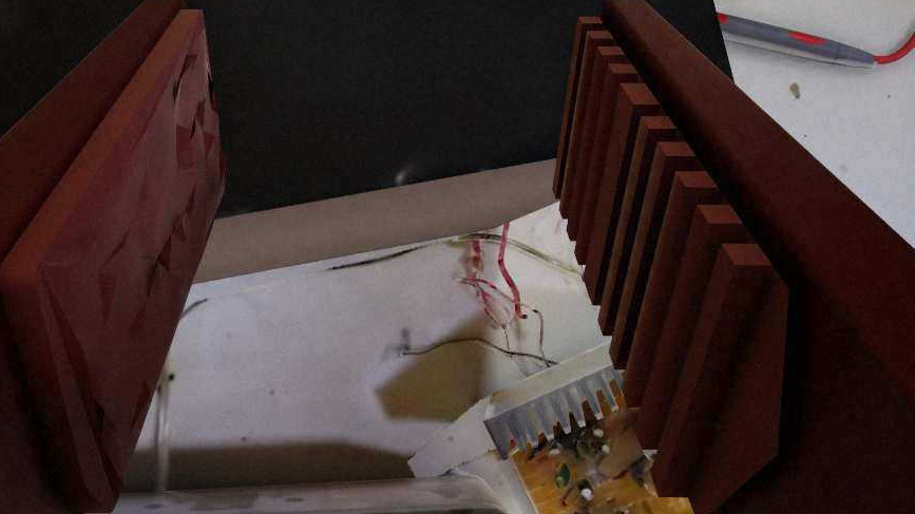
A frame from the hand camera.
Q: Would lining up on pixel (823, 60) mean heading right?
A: Yes
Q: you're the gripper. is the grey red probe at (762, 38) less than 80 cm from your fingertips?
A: Yes
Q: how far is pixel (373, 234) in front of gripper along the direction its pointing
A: Pixel (373, 234) is 13.5 cm ahead.
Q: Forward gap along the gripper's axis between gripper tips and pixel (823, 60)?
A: About 28.8 cm along the axis.
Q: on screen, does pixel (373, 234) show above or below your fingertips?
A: In the photo, pixel (373, 234) is below the fingertips.
